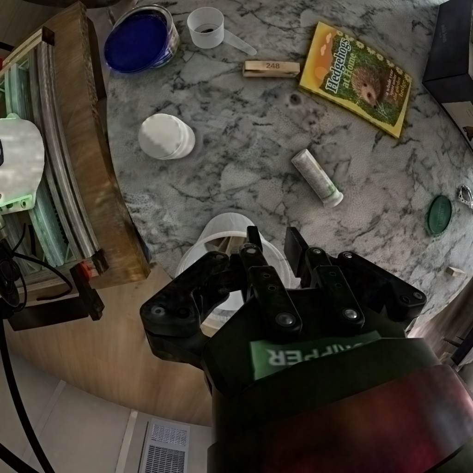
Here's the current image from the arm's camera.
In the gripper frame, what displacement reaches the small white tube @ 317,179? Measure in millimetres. Using the gripper's own axes, the move from the fingertips to the small white tube @ 317,179 is 91 mm to the right, 18 mm up and 145 mm forward.
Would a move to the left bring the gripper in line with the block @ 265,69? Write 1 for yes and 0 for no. 0
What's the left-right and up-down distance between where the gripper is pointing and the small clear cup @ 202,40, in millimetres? The alignment correction needed for the small clear cup @ 202,40 in the gripper's frame is 65 mm to the left and 213 mm up.
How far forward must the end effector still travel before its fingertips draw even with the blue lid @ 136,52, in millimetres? Measured along the approach axis, the fingertips are short of the blue lid @ 136,52 by 125 mm.
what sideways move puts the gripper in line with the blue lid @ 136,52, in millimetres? The left/right displacement of the blue lid @ 136,52 relative to the tool tip is 142 mm to the left.
